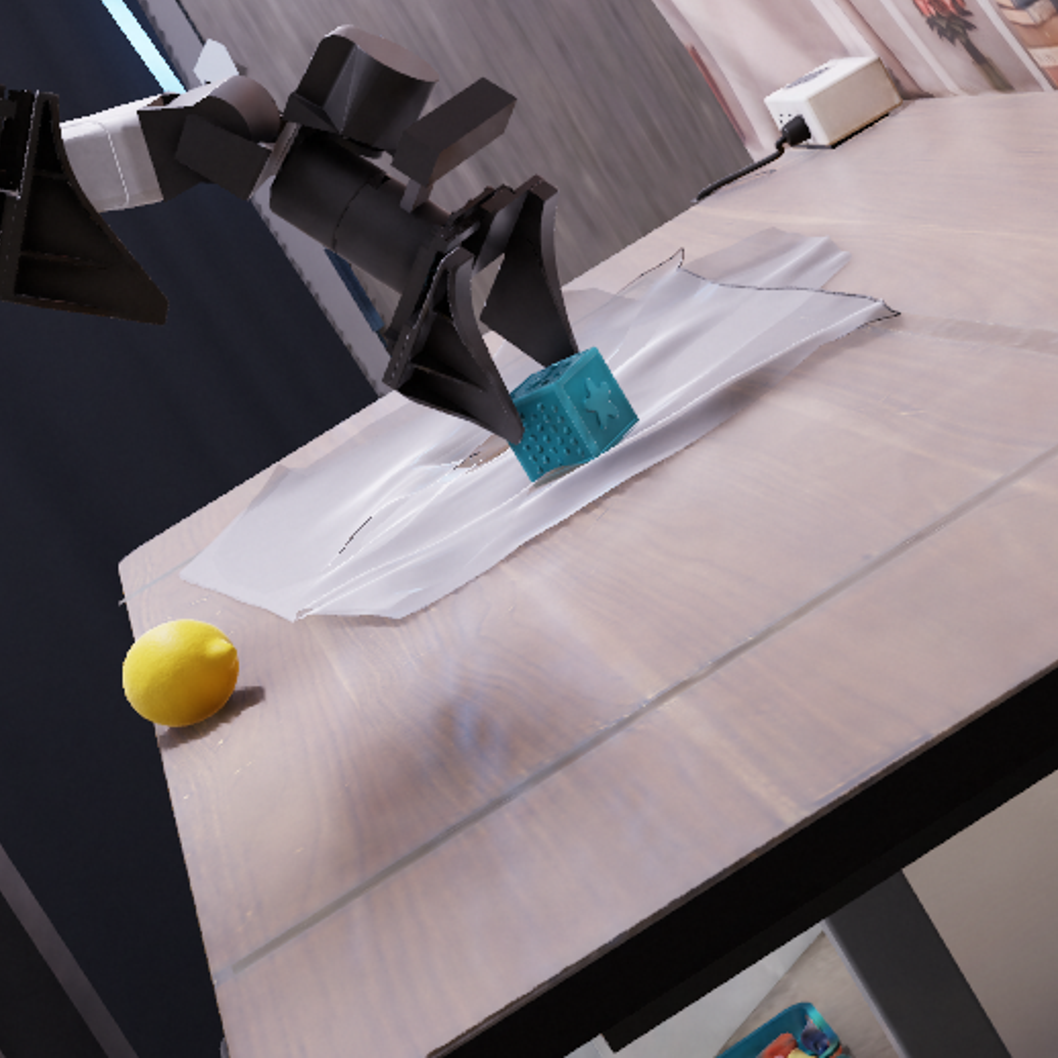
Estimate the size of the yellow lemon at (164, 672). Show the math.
Actual size ≈ 6.6 cm
Endpoints: (123, 672), (238, 672)
Size in the image = 238 - 123 = 115 px
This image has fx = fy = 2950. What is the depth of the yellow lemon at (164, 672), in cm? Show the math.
Depth = focal length * actual size / size in the image = 2950 * 6.6 / 115 = 169.3 cm
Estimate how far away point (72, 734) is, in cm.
362.2
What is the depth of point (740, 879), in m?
0.997
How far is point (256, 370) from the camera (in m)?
3.599
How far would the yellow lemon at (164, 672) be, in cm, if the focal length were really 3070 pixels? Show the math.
Depth = focal length * actual size / size in the image = 3070 * 6.6 / 115 = 176.2 cm
